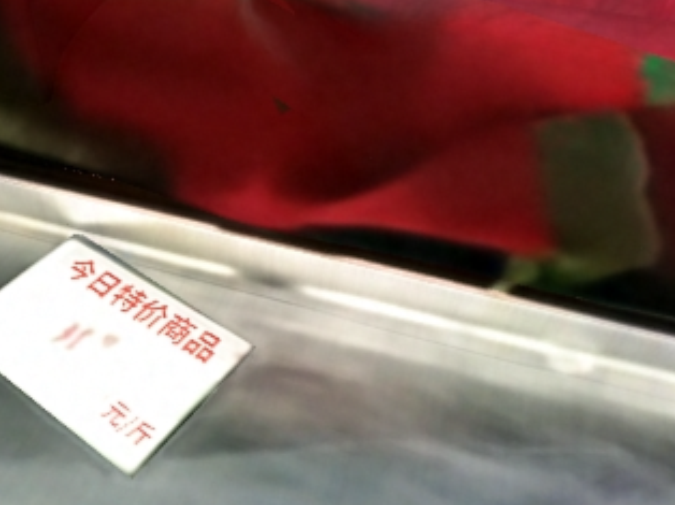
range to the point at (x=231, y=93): 34.4 centimetres
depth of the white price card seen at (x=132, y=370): 29.9 centimetres
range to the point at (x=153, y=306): 33.0 centimetres
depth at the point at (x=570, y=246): 33.0 centimetres
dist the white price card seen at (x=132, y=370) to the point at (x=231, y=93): 15.9 centimetres
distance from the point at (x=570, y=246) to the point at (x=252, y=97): 18.3 centimetres
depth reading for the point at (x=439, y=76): 30.6 centimetres
